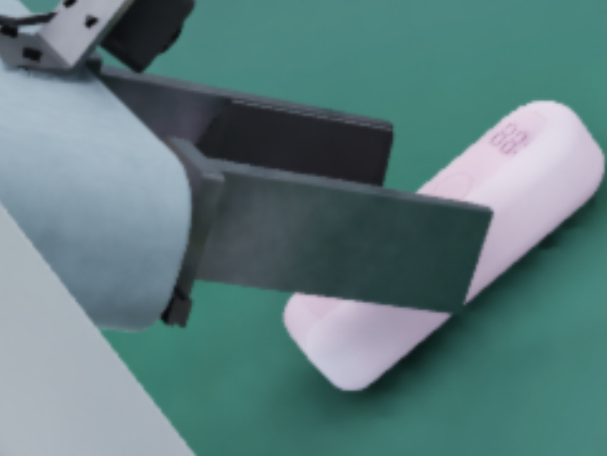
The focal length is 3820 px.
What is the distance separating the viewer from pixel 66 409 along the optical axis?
31.28 inches

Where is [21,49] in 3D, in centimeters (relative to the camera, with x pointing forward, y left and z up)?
(95.7, 7.0, 4.5)

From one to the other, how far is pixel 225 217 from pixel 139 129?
38mm

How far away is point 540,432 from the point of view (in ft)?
3.186

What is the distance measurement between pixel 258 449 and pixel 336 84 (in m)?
0.153

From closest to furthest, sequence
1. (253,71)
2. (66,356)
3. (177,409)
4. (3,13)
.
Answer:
(66,356) → (3,13) → (177,409) → (253,71)

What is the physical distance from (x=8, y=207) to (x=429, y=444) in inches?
6.27

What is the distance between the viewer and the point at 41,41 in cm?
96.9

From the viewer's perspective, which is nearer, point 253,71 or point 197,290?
point 197,290

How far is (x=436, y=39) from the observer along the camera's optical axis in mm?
1131

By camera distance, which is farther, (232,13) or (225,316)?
(232,13)

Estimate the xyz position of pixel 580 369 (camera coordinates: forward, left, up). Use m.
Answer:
(0.980, -0.071, -0.036)

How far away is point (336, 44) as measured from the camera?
3.808ft

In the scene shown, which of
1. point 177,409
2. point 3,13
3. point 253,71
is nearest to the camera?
point 3,13

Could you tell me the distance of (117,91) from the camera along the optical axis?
100.9cm

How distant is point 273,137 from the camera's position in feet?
3.377

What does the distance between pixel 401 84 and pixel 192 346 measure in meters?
0.104

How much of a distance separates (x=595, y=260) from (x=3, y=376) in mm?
269

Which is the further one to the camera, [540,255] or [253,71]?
[253,71]

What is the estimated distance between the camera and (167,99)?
1.015m

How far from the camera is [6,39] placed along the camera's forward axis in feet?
3.156

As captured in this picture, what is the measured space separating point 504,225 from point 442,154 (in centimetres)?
7.4

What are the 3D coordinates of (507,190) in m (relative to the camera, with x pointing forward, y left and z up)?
(1.014, -0.054, 0.010)
